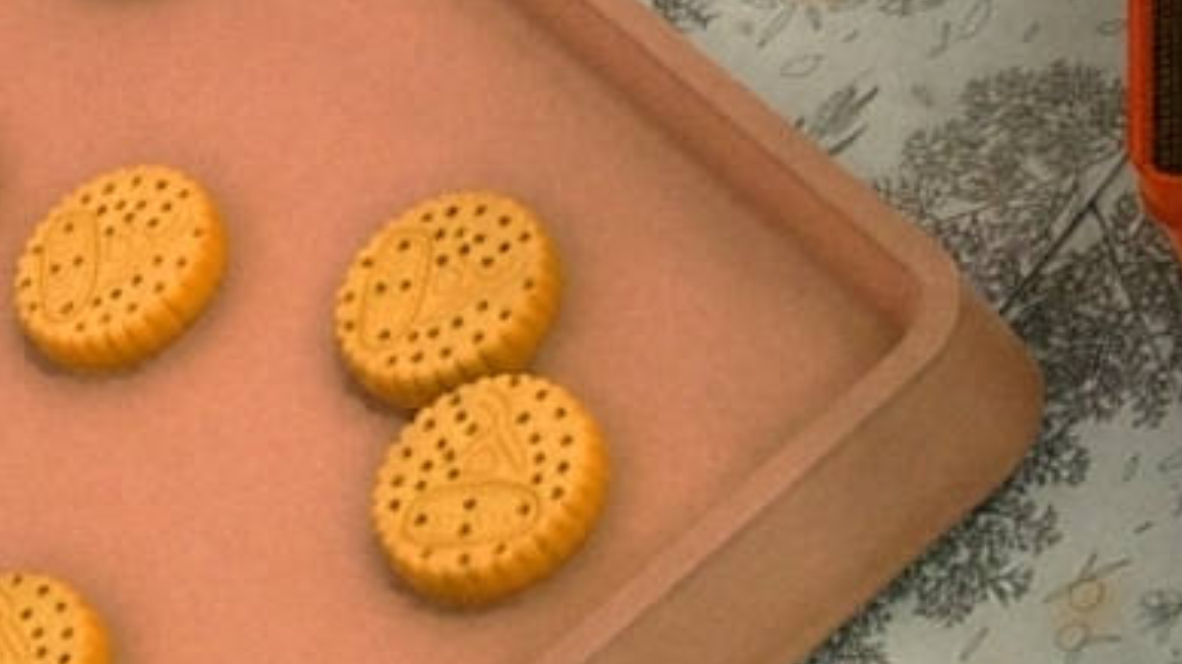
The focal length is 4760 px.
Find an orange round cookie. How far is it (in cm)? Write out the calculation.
Location: (424, 275)
Opposite edges: (335, 338), (559, 256)
Apparent size = √((559 - 335)² + (338 - 256)²) = 239 px
Actual size ≈ 4.9 cm
Distance = focal length · actual size / apparent size = 4760 · 4.9 / 239 = 97.6 cm
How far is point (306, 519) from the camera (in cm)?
97.5
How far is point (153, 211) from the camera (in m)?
1.03
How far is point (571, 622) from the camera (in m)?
0.93
